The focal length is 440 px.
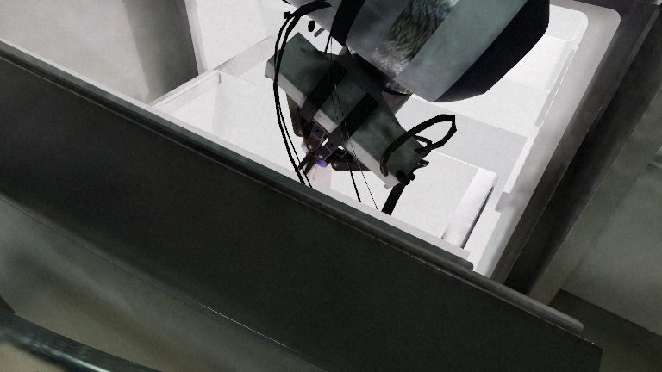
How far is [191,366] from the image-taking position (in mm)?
239

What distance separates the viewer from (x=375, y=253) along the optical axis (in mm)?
199

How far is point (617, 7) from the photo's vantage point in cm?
48.6

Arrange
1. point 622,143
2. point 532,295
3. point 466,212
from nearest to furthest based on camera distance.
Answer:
point 466,212
point 622,143
point 532,295

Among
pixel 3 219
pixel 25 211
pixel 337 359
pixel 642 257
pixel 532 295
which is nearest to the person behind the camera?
pixel 337 359

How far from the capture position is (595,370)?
0.537ft

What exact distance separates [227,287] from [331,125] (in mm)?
170

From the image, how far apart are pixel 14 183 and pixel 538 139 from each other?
61.1 cm

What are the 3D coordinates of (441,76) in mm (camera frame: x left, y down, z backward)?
(-57, -57, -227)

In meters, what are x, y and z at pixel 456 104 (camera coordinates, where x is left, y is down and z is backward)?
(-0.394, -0.256, -1.382)

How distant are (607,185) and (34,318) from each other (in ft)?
2.660

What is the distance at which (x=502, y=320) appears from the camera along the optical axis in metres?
0.177

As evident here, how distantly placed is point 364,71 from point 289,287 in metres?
0.216

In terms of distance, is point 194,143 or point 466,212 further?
point 466,212

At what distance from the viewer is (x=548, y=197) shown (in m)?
0.671

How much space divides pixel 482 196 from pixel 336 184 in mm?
295

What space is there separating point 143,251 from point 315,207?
83mm

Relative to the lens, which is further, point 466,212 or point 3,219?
point 466,212

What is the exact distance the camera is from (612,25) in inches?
19.61

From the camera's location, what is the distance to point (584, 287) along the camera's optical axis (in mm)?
919

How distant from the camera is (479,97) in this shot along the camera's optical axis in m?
1.327

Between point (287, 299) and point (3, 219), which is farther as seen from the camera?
point (3, 219)

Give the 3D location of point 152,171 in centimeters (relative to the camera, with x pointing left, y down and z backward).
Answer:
(9.4, -0.7, -23.2)
